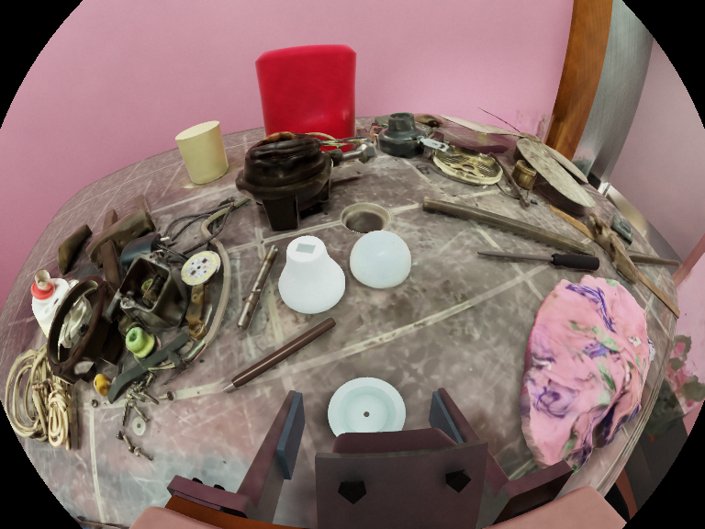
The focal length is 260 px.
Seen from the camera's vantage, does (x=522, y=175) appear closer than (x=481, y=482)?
No

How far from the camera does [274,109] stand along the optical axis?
320 mm

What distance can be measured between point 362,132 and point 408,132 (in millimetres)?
114

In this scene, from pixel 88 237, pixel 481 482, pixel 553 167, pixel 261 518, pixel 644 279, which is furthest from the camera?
pixel 553 167

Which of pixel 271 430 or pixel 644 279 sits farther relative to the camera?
pixel 644 279

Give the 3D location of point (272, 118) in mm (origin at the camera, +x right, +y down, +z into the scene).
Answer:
(-120, -219, 334)

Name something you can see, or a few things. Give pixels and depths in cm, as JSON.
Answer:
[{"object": "pink patterned cloth", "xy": [565, 360], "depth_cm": 15.0}, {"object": "dirty fan blade assembly", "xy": [536, 158], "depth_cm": 35.7}, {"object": "dark brown round housing", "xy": [107, 343], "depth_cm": 16.1}, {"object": "dark brown motor", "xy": [271, 179], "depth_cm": 23.1}]

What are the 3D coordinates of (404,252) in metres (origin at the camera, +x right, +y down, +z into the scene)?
(0.045, -0.011, 0.221)

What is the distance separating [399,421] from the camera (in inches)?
5.71

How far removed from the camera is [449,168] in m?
0.359

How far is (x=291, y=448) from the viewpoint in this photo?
0.089 m

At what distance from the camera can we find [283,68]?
267 mm

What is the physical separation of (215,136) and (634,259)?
0.686 metres

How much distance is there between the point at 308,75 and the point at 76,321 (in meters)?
0.423

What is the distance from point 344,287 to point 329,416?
0.354 ft

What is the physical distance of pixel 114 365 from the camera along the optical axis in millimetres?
154

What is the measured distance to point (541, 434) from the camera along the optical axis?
120mm

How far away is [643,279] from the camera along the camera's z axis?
22.1cm
